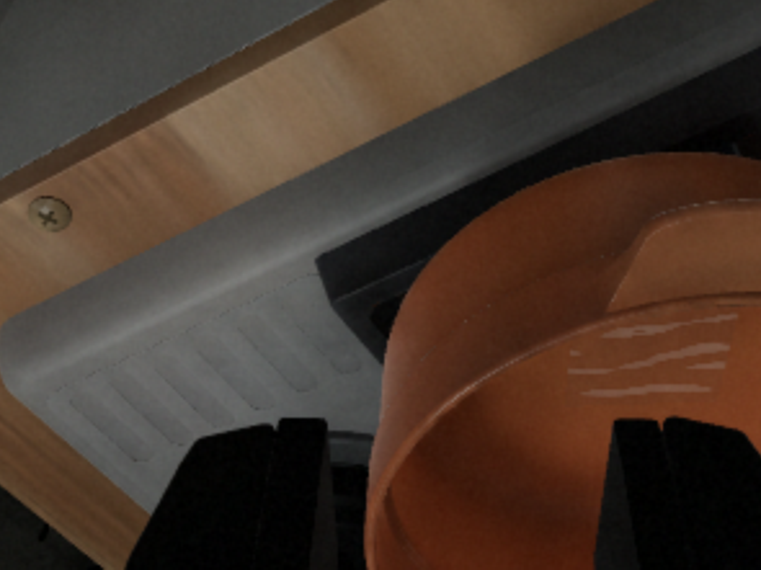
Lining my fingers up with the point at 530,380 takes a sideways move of 1.2cm to the right.
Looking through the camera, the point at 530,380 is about 19.3cm away.
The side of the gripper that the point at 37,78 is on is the left.
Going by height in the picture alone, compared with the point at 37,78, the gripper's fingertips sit lower.
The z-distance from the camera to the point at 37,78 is 26.0cm.
